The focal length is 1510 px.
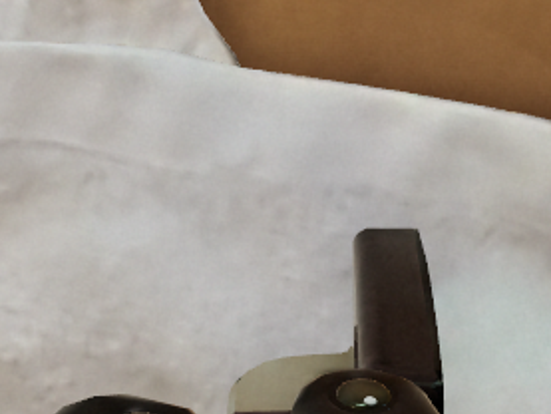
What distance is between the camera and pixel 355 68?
176mm

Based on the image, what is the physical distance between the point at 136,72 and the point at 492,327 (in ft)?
0.172

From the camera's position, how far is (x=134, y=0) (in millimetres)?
171

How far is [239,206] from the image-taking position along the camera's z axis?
17.9cm

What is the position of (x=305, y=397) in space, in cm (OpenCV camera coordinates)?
(0.2, 1.6, 12.4)

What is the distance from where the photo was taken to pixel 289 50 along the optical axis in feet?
0.577

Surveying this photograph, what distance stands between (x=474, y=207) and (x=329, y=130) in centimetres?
1.9

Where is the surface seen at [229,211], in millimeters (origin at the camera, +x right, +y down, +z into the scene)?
(-5, 1, 180)

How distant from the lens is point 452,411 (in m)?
0.187

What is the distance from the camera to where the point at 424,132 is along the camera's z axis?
0.174 metres

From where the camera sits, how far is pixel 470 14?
0.173 metres

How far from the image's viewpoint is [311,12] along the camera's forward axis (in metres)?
0.174

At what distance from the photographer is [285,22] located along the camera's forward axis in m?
0.175

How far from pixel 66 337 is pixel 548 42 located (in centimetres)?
6.9

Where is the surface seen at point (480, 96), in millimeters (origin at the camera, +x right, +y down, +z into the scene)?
(24, -13, 177)

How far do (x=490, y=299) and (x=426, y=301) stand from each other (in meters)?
0.035
